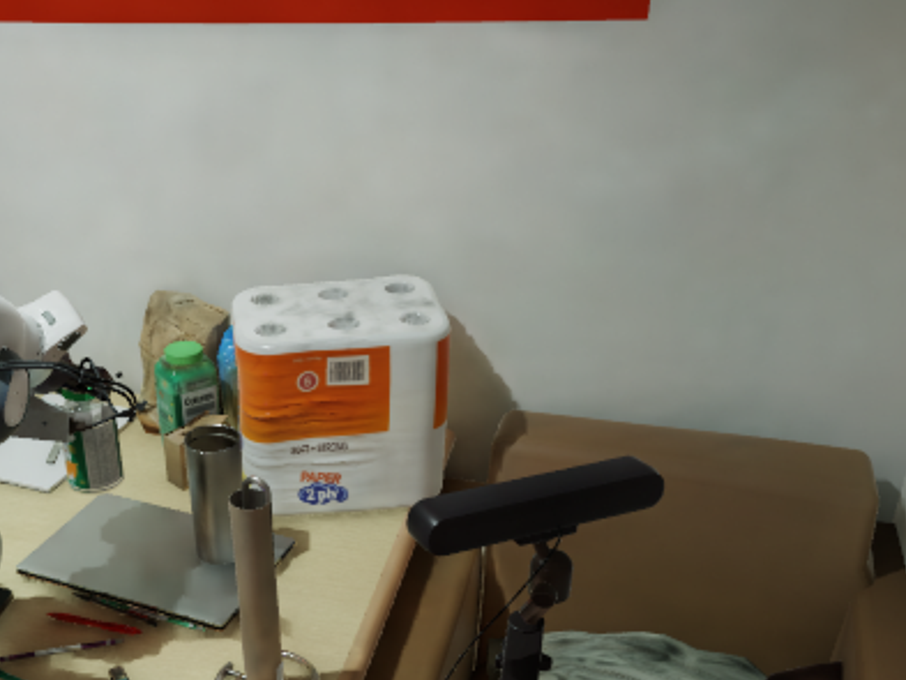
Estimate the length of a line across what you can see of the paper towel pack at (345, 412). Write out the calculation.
Actual size ≈ 36.9 cm
Endpoints: (338, 281), (352, 511)
Size in the image = √((352 − 338)² + (511 − 281)²) = 230 px
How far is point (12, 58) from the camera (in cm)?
190.9
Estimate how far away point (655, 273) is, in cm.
178.5
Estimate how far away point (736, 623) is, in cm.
181.8
